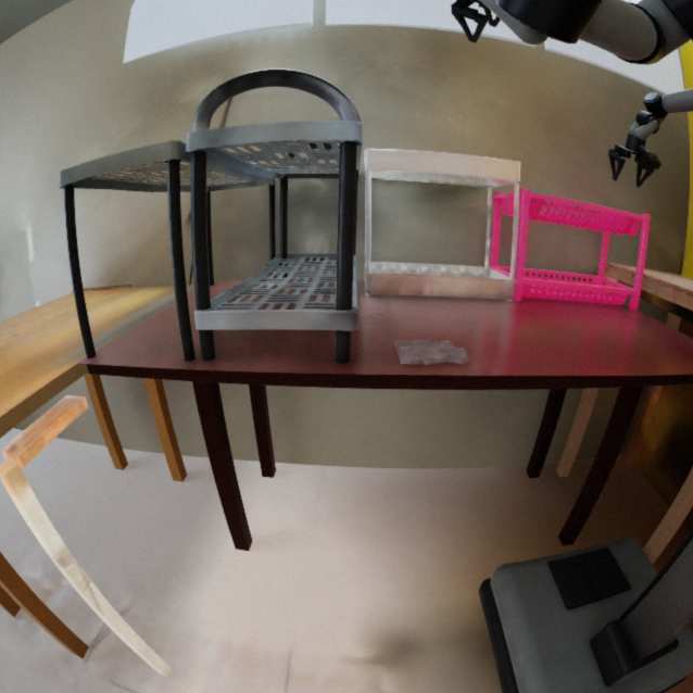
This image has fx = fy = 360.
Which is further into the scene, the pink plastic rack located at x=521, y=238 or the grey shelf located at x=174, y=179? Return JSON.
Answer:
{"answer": "pink plastic rack"}
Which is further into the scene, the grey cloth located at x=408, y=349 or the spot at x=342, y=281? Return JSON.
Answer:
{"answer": "grey cloth located at x=408, y=349"}
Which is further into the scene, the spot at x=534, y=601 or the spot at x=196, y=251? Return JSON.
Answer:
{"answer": "spot at x=534, y=601"}
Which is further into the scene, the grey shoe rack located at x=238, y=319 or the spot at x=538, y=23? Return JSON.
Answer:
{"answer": "grey shoe rack located at x=238, y=319"}
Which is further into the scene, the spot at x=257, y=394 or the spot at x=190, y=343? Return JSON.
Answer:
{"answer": "spot at x=257, y=394"}
